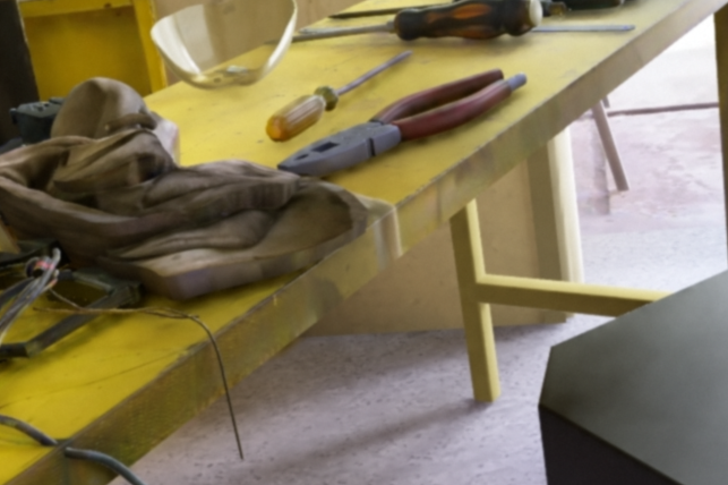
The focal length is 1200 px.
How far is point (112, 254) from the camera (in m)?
0.54
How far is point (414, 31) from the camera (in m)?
0.93
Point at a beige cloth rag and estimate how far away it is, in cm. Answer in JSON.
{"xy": [145, 221], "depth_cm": 53.9}
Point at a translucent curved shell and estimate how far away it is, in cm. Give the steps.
Pixel: (224, 37)
Edges: (159, 55), (293, 34)
Apparent size = √((293 − 159)² + (55 − 34)²) = 136 px
Real size ≈ 9.8 cm
Distance = focal length × real size ÷ apparent size = 1200 × 9.8 ÷ 136 = 86.5 cm
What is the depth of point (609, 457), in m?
0.78
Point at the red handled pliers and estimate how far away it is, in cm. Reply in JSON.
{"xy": [439, 103], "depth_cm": 74.6}
